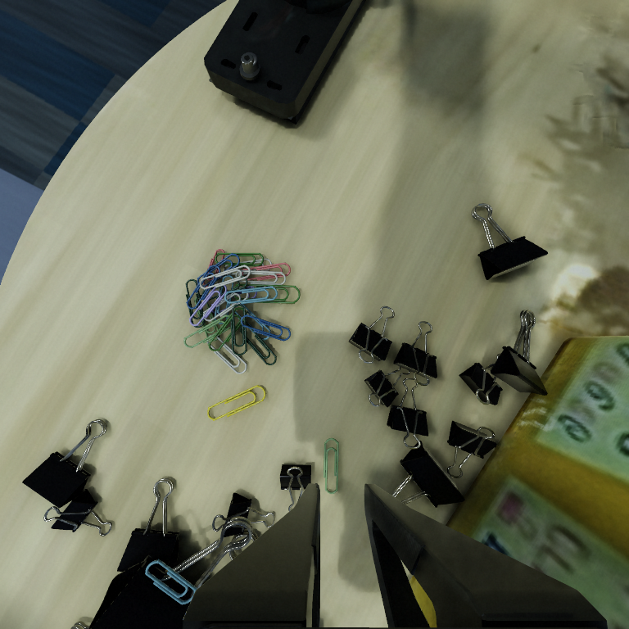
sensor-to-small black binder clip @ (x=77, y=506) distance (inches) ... 5
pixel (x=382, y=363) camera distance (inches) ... 6
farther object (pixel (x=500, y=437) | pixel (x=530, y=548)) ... pixel (x=500, y=437)
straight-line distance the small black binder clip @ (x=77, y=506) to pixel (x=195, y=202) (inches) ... 8
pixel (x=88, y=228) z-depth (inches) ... 6
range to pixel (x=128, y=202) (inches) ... 6
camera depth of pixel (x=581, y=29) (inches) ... 7
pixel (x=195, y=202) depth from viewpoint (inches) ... 6
